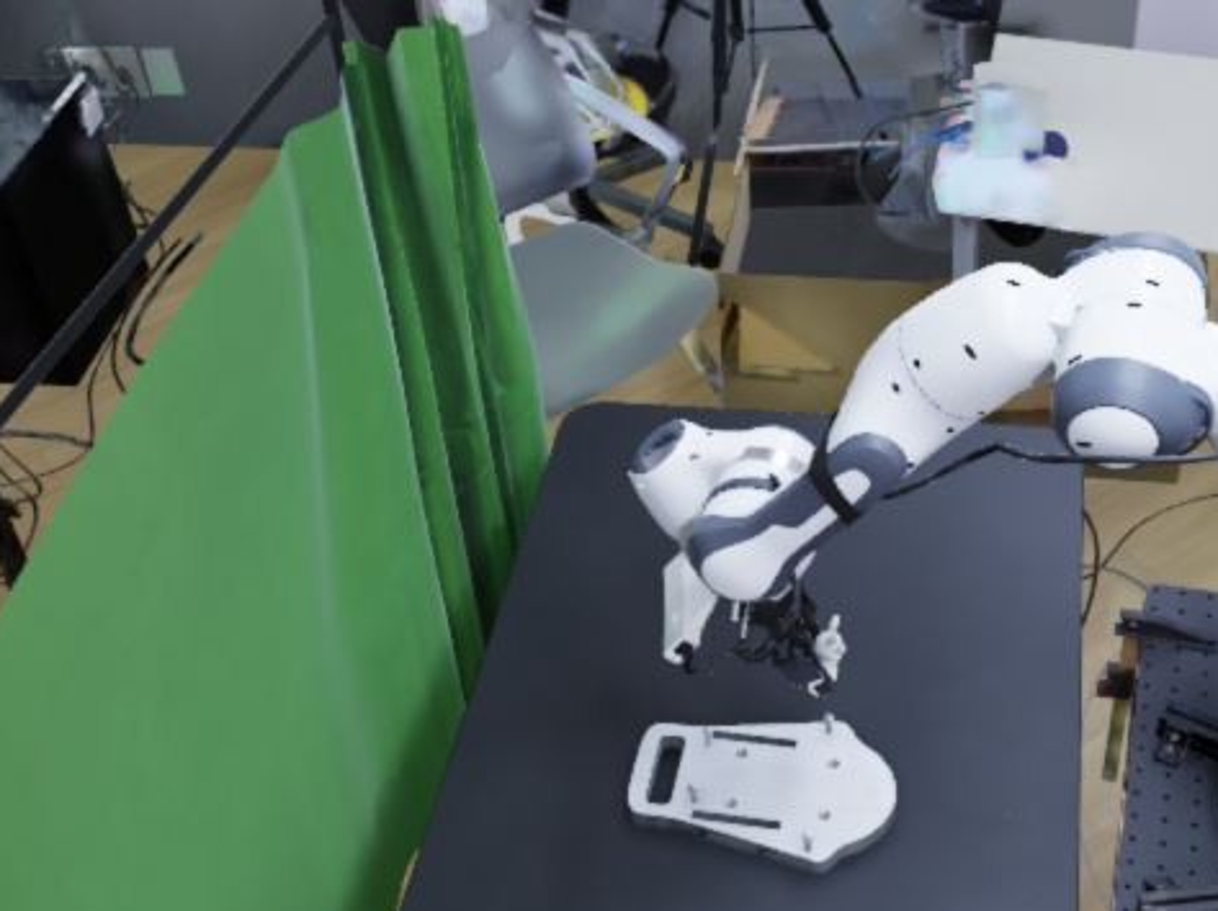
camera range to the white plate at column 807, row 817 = 6 feet
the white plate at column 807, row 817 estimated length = 1 foot
